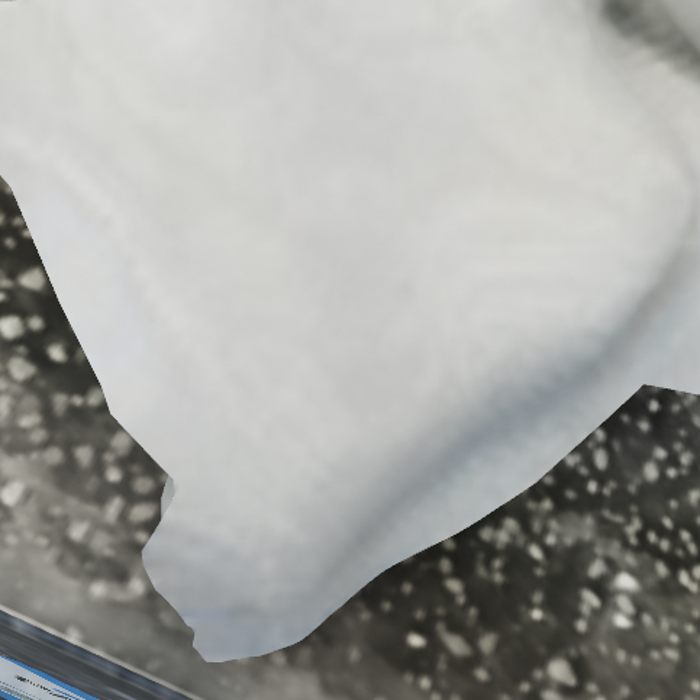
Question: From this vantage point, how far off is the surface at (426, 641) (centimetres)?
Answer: around 12.4 centimetres

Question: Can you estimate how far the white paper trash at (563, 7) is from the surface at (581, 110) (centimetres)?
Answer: around 0.9 centimetres

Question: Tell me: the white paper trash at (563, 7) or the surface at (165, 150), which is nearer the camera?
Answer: the surface at (165, 150)

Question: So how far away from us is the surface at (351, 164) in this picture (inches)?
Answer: around 2.6 inches

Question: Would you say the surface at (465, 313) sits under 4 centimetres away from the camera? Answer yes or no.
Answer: no

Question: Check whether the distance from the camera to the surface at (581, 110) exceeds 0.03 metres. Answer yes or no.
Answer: yes

